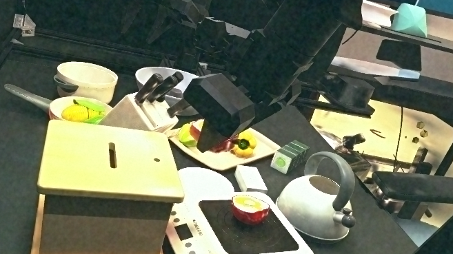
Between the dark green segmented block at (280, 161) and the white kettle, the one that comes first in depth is the white kettle.
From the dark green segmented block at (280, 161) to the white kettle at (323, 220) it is 8.2 in.
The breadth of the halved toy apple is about 2.0 in.
